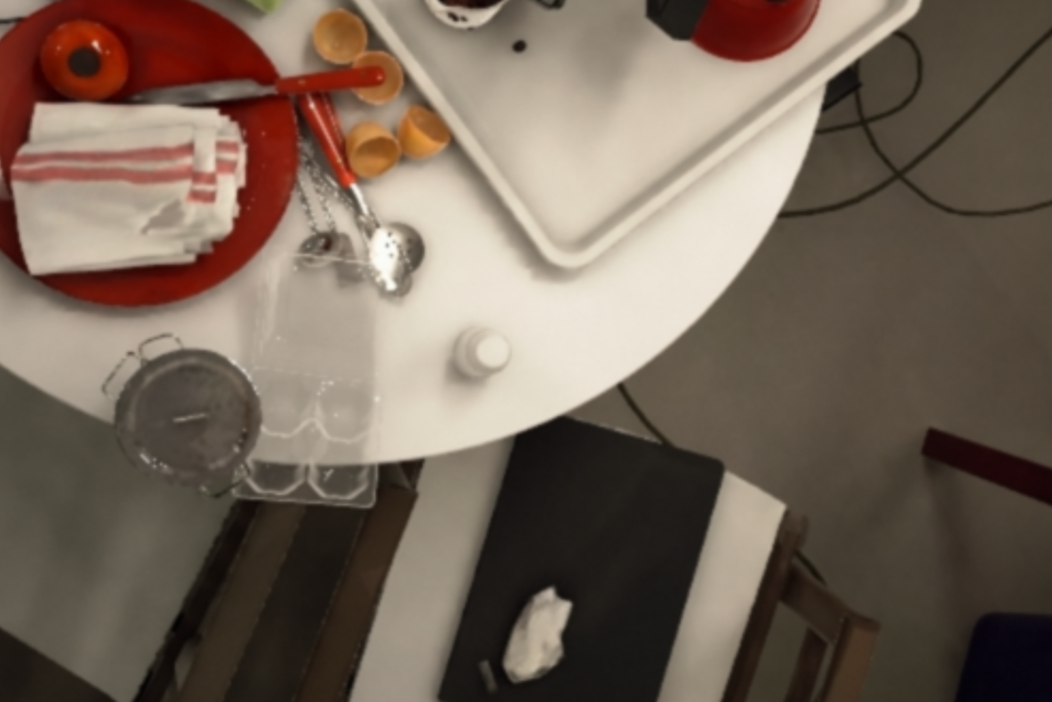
Operator: Sanity check: how long is the red-striped white towel at (x=131, y=184) really? Answer in centimetres.
Robot: 16.1
Operator: Quick one: depth of the skimmer at (x=376, y=242)? Answer in centimetres.
Robot: 116.0
Operator: If you measured from the camera, would the clear plastic egg carton at (x=306, y=310) or the black rectangular slab at (x=619, y=628) be closer?
Robot: clear plastic egg carton
Operator: need width of the red-striped white towel at (x=131, y=184)
Answer in centimetres.
Robot: 10.6
